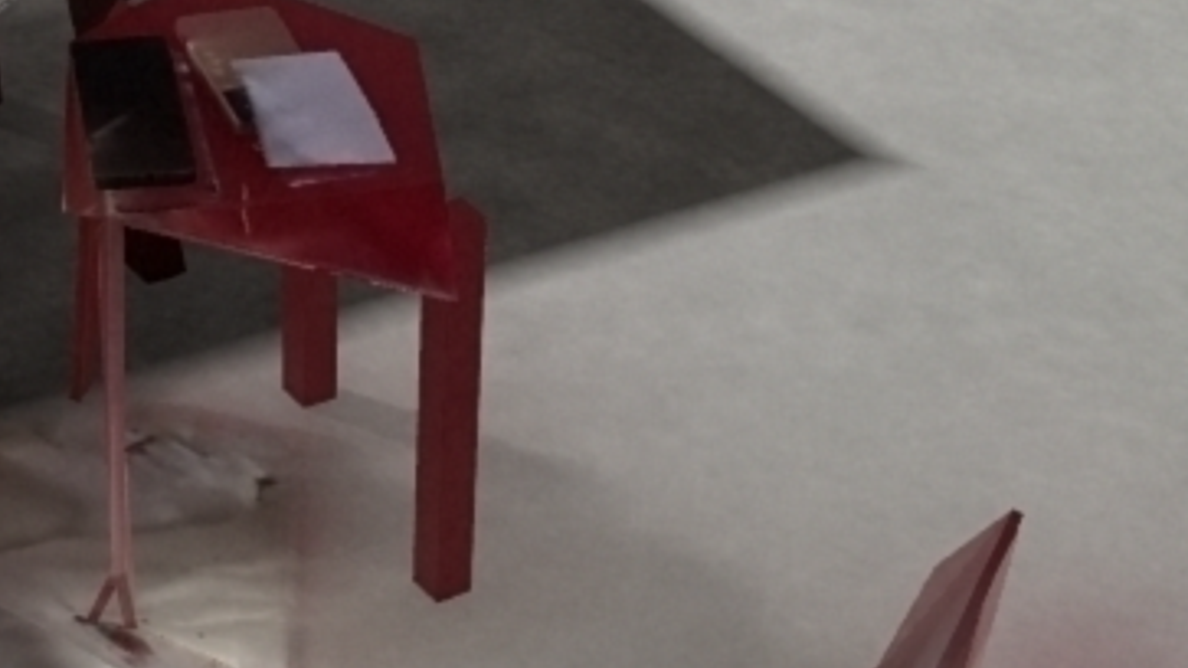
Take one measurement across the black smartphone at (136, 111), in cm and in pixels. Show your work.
Actual size ≈ 6.4 cm
Edges: (82, 121), (183, 104)
Size in the image = √((183 − 82)² + (121 − 104)²) = 102 px
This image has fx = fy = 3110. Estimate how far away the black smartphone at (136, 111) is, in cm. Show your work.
Distance from the camera = focal length × actual size / size in the image = 3110 × 6.4 / 102 = 195.1 cm
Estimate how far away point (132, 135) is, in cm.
196.1
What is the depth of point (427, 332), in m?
2.046
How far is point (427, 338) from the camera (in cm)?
204.9
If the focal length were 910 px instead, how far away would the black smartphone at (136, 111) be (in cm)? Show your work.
Distance from the camera = focal length × actual size / size in the image = 910 × 6.4 / 102 = 57.1 cm
